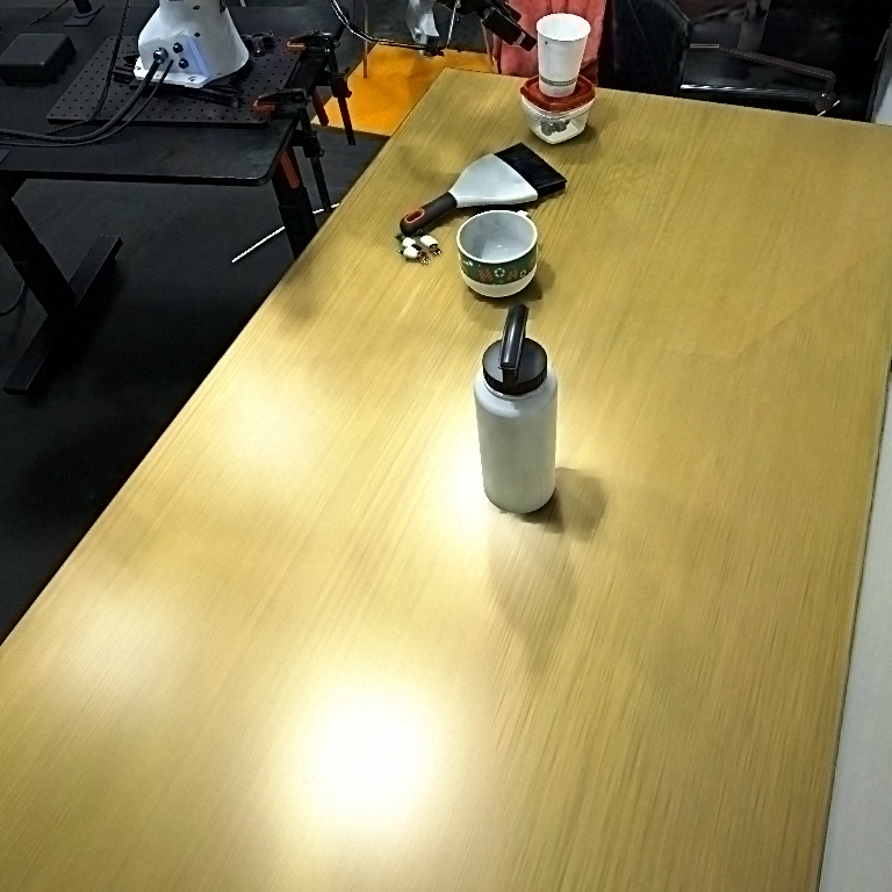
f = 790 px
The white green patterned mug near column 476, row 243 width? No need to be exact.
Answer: 0.1 meters
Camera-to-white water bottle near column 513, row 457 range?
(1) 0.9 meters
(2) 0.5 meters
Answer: 1
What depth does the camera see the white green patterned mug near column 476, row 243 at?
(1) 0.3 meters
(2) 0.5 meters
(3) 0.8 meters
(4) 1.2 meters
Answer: 4
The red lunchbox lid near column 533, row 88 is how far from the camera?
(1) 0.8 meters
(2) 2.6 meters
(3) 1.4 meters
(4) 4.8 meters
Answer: 3
